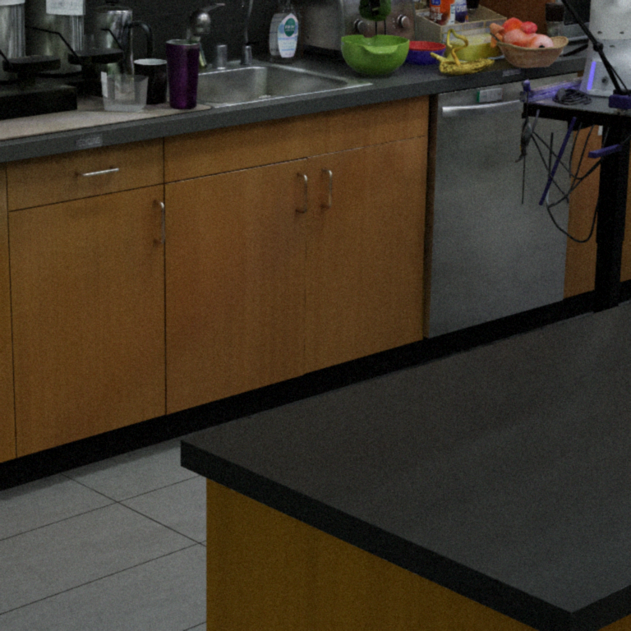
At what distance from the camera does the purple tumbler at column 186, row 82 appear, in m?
About 4.23 m.
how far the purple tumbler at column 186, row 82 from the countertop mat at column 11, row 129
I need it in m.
About 0.46 m.
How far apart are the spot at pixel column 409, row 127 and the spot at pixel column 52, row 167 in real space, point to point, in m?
About 1.16 m.
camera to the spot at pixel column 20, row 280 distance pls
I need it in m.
About 3.99 m.
